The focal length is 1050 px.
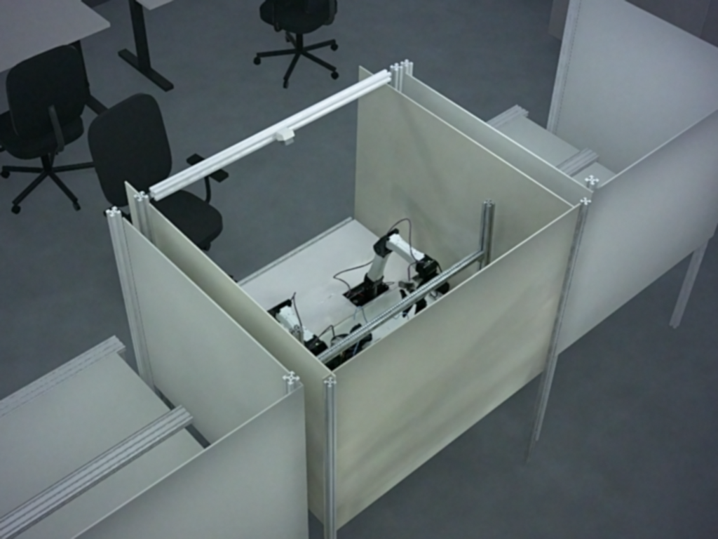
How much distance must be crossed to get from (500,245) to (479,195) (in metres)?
0.239

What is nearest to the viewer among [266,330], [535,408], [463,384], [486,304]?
[266,330]

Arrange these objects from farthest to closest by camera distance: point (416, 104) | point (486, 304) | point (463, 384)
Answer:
point (416, 104) → point (463, 384) → point (486, 304)

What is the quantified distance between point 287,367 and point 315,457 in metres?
0.415

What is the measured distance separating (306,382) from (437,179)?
4.503 feet

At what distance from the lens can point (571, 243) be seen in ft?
13.692

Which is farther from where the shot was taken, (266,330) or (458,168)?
(458,168)

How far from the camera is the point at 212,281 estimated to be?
384.3 cm

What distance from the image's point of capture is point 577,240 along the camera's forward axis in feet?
13.585

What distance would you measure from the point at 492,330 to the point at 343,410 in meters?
0.799

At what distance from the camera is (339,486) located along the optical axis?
3.923m

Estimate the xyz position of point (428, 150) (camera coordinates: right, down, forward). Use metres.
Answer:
(0.304, -0.517, 4.553)

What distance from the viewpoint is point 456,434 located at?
4430 mm

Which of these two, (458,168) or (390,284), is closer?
(458,168)

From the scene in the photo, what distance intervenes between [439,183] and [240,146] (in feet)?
3.120

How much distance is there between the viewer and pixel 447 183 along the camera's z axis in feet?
14.955

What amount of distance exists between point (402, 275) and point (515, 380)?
80.2 centimetres

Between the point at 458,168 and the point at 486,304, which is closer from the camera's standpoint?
the point at 486,304

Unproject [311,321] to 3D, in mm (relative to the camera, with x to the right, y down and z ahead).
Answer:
(-217, 240, 4797)

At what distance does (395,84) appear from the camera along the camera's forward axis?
4.562 m

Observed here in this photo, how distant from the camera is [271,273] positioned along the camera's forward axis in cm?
501.3

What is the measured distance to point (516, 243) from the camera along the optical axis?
4385 mm

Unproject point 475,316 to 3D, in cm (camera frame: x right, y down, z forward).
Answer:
(43.5, 17.5, 392.4)
